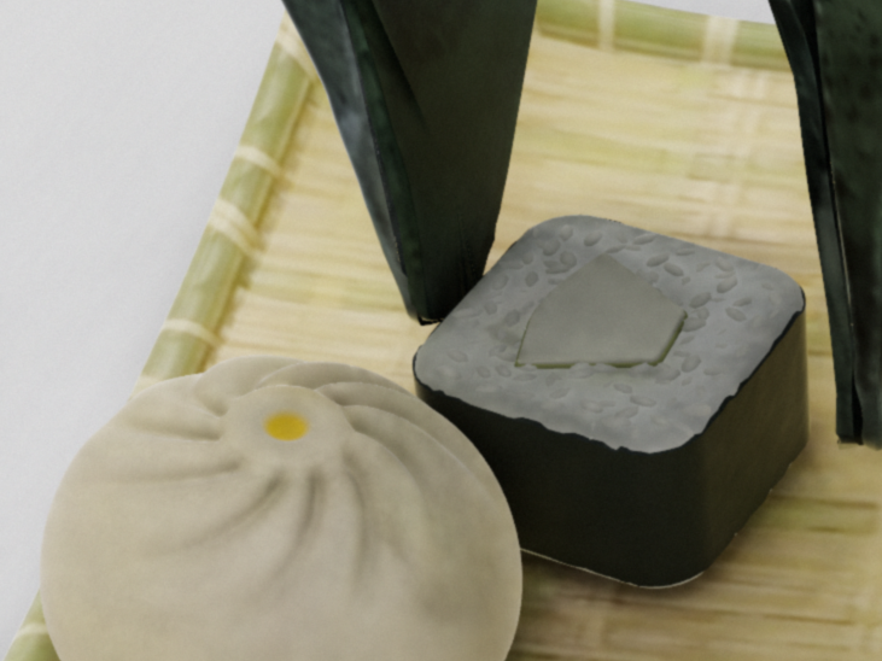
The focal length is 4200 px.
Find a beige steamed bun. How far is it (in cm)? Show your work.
Position in the image: (346, 623)
Opposite edges: (40, 565), (520, 565)
Apparent size = 520 − 40 = 480 px
Physical size ≈ 5.7 cm
Distance from the camera = focal length × physical size / apparent size = 4200 × 5.7 / 480 = 49.9 cm
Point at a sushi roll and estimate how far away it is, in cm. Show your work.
Position in the image: (696, 369)
Opposite edges: (424, 342), (798, 454)
Apparent size = √((798 − 424)² + (454 − 342)²) = 390 px
Physical size ≈ 5.1 cm
Distance from the camera = focal length × physical size / apparent size = 4200 × 5.1 / 390 = 54.9 cm
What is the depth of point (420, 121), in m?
0.52
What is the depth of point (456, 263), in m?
0.54
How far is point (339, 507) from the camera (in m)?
0.49
